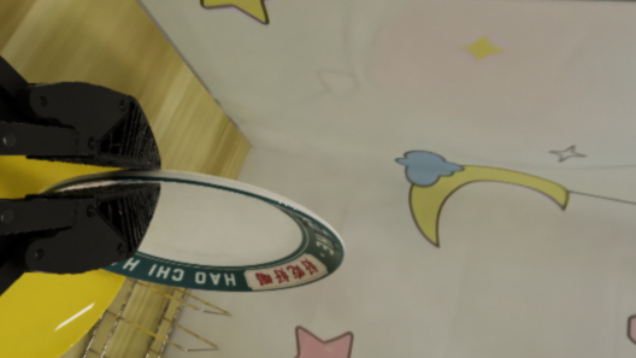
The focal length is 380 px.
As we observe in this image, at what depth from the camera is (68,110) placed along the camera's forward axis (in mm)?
106

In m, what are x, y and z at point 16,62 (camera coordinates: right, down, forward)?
(-0.205, -0.079, 0.234)

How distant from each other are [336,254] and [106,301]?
23.4 centimetres

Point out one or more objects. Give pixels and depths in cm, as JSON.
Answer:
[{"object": "wire plate rack", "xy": [125, 299], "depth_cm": 36.4}]

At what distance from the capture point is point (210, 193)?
0.697ft

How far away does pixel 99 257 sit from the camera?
0.406 feet

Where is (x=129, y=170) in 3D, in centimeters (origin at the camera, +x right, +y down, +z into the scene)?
(-8.8, -0.4, 16.8)

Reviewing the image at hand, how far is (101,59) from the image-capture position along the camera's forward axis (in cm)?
29.5

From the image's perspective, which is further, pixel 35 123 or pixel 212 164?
pixel 212 164

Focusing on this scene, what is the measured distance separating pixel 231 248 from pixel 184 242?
3.6 centimetres

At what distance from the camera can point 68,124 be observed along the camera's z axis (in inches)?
4.18

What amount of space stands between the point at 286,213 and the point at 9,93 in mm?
157

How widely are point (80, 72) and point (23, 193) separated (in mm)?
101

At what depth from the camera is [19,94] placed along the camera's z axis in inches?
3.61

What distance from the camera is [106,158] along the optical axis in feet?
0.414

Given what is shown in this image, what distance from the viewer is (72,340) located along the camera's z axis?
1.025ft

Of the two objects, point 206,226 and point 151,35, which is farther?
point 151,35

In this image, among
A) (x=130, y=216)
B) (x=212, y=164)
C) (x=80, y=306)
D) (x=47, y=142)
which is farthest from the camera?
(x=212, y=164)
